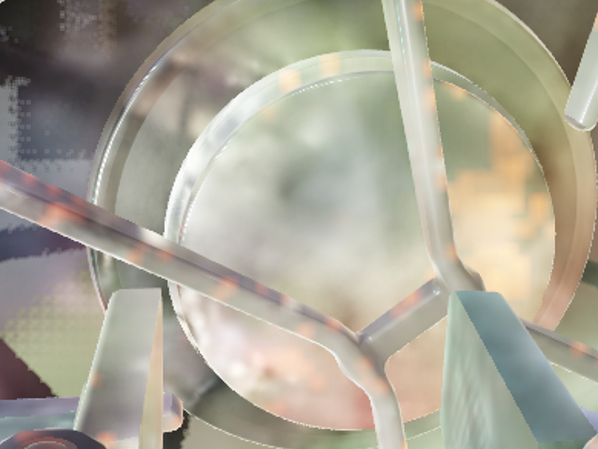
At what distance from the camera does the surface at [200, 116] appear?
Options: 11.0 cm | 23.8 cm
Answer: 23.8 cm
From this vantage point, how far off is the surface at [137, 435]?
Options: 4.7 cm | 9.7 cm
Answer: 9.7 cm
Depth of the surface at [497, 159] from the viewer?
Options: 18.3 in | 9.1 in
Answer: 9.1 in
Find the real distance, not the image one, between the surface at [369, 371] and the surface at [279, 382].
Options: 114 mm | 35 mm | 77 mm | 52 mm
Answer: 35 mm
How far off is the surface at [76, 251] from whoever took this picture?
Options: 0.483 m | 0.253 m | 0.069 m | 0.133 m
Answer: 0.253 m
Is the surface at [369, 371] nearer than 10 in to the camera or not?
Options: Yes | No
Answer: Yes
